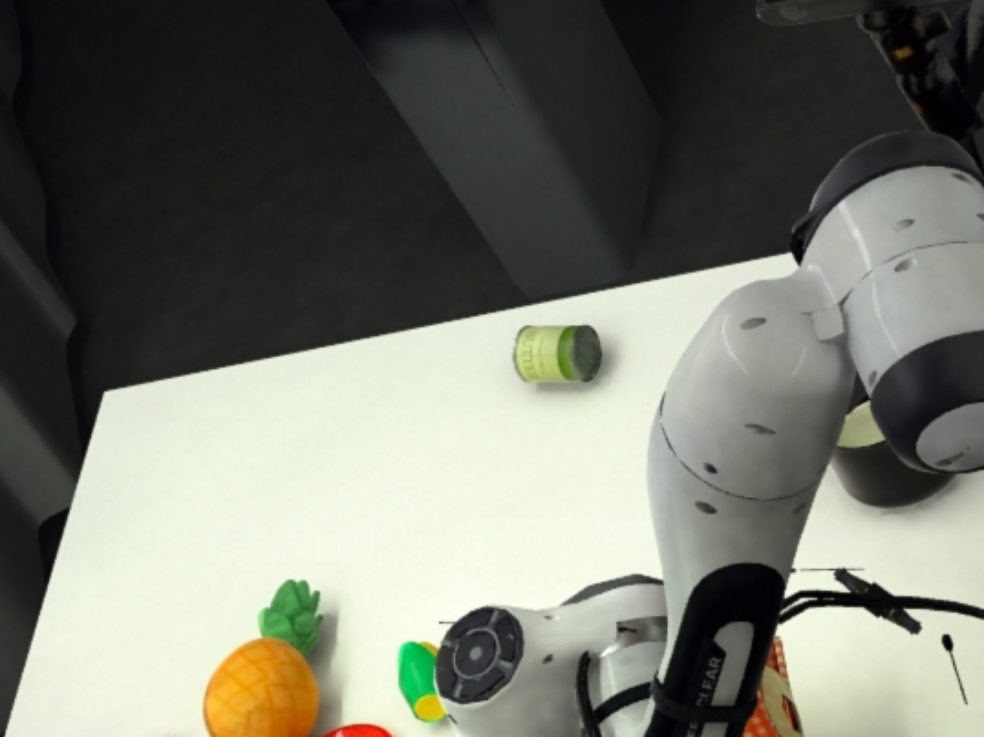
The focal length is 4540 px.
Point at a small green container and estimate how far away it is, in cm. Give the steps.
Position in the image: (542, 346)
Edge pixels: (512, 353), (601, 353)
Size in the image = 601 − 512 = 89 px
Physical size ≈ 7.3 cm
Distance from the camera = focal length × physical size / size in the image = 4540 × 7.3 / 89 = 372.4 cm
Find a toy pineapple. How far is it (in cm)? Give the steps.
Position in the image: (271, 699)
Edge pixels: (238, 647), (318, 707)
Size in the image = √((318 − 238)² + (707 − 647)²) = 100 px
Physical size ≈ 7.8 cm
Distance from the camera = focal length × physical size / size in the image = 4540 × 7.8 / 100 = 354.1 cm
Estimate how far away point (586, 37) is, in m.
5.02
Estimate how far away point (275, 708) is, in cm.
353.8
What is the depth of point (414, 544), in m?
3.69
